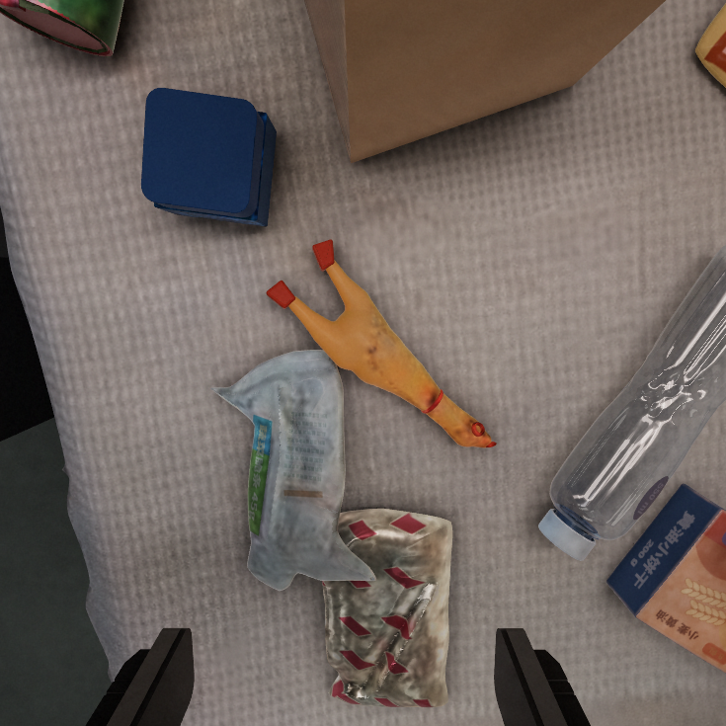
Which has the larger depth value, the orange toy at (363, 344) or the point at (169, 605)? The point at (169, 605).
How far is the point at (135, 300) away from the green chip can at (104, 5)? 17.5 cm.
Estimate the camera's range to the green chip can at (104, 5). 29.6 cm.
Let me check the distance from the point at (422, 317) to the blue cube at (211, 142). 17.4 cm.
Range to the blue cube at (211, 142)? 29.2 cm.
Which lies at the greater depth: the clear plastic bottle at (714, 306) or the point at (138, 606)? The point at (138, 606).
Give an estimate of the distance between the orange toy at (363, 344) and the point at (138, 606). 27.6 cm.
